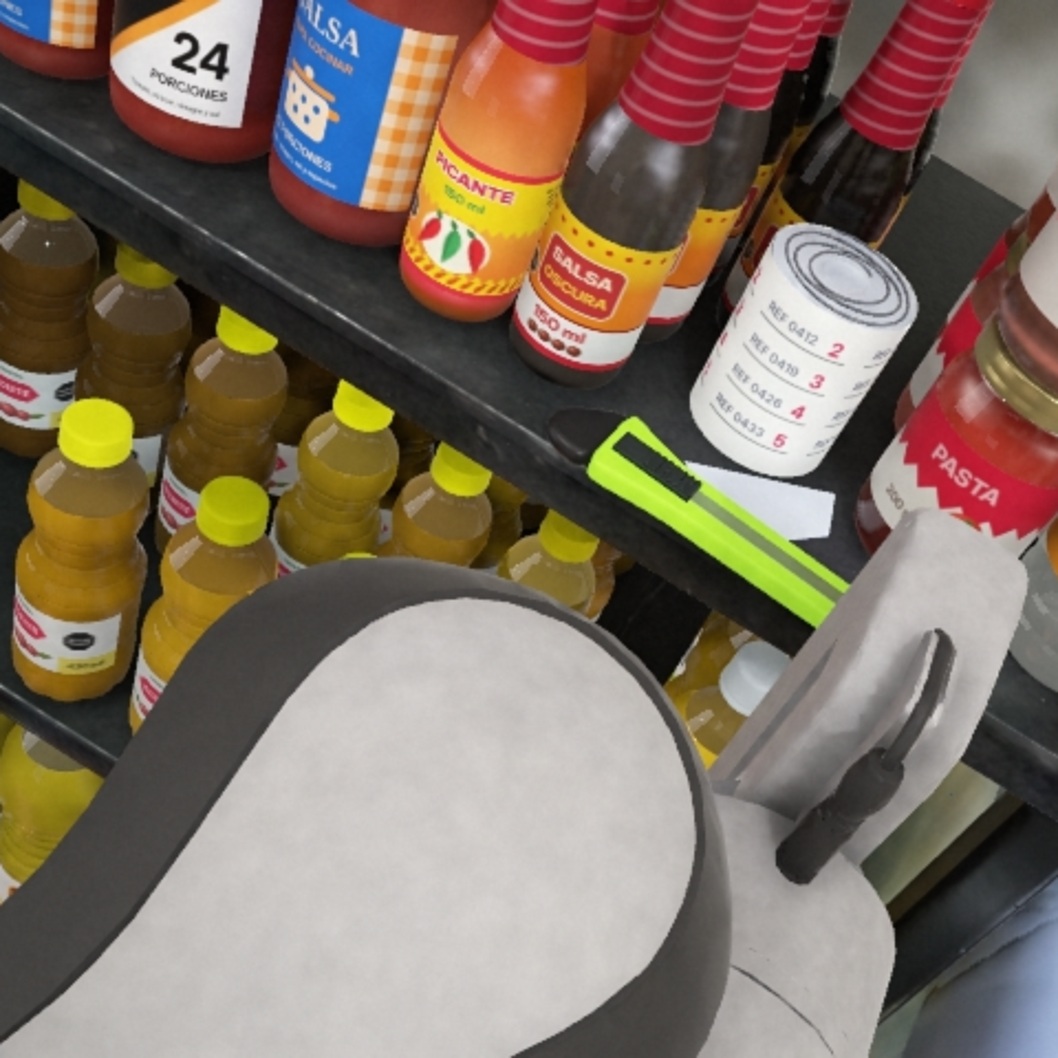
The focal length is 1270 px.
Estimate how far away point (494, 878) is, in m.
0.169
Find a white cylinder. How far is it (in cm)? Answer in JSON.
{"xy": [816, 347], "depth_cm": 43.9}
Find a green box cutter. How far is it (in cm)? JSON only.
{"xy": [611, 439], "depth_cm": 44.7}
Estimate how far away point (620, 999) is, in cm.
17.6
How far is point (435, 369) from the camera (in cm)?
45.0
